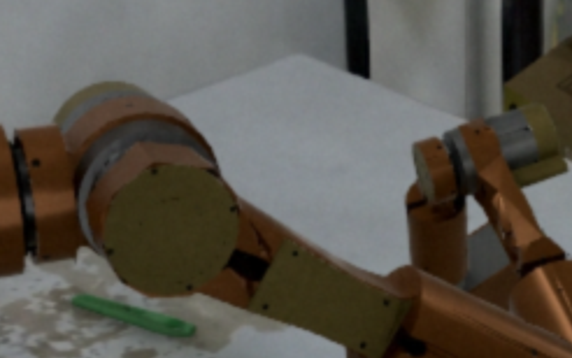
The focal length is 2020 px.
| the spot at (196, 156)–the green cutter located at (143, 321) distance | 86.9 cm. |
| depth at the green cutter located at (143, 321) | 188.7 cm. |
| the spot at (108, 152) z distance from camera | 105.3 cm. |
